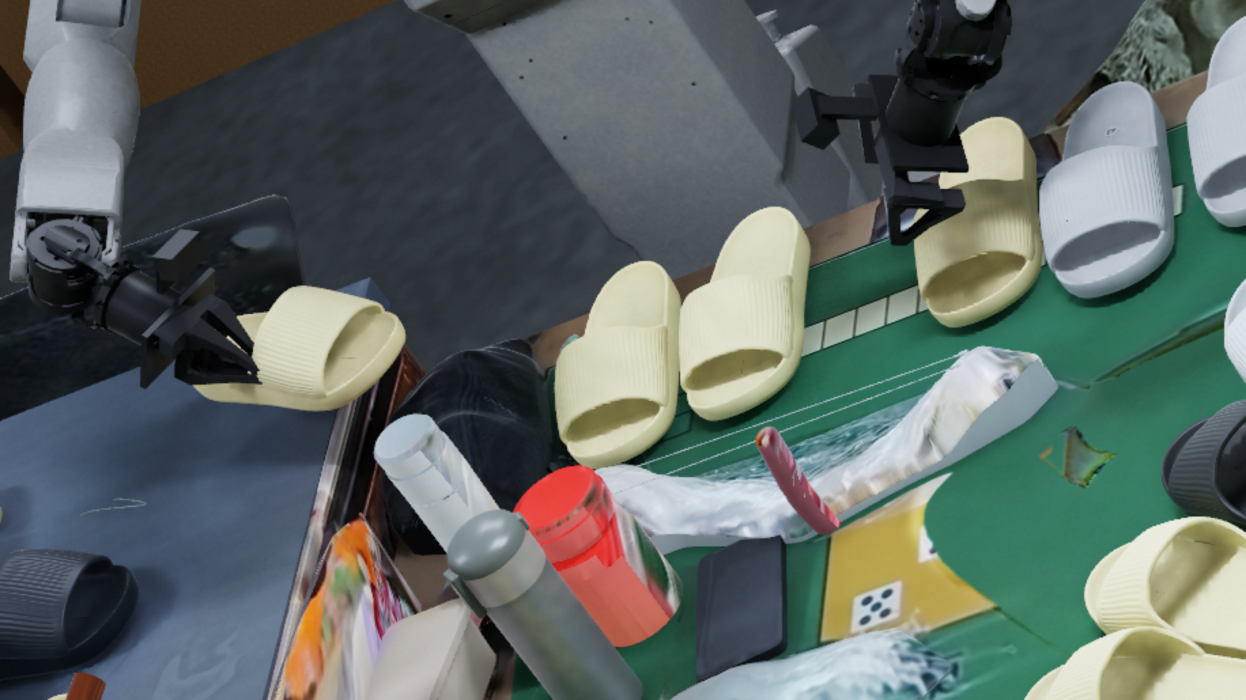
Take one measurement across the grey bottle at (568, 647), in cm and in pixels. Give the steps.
Actual span ≈ 6.4 cm
Edge pixels: (534, 674), (598, 625)
Apparent span = √((598 − 534)² + (674 − 625)²) = 81 px
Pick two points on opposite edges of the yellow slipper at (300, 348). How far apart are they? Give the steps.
Actual span ≈ 10.7 cm
Edge pixels: (294, 408), (307, 286)
Apparent span = √((307 − 294)² + (408 − 286)²) = 123 px
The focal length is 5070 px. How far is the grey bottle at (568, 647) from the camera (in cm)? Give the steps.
Distance = focal length × actual span ÷ apparent span = 5070 × 6.4 ÷ 81 = 400.6 cm
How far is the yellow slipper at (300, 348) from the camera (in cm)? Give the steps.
Distance = focal length × actual span ÷ apparent span = 5070 × 10.7 ÷ 123 = 441.0 cm
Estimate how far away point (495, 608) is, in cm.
402.6
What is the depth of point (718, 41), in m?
4.598
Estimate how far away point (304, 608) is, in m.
4.195
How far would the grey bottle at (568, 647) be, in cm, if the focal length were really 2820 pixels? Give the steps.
Distance = focal length × actual span ÷ apparent span = 2820 × 6.4 ÷ 81 = 222.8 cm
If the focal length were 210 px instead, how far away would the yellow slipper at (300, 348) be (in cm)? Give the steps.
Distance = focal length × actual span ÷ apparent span = 210 × 10.7 ÷ 123 = 18.3 cm
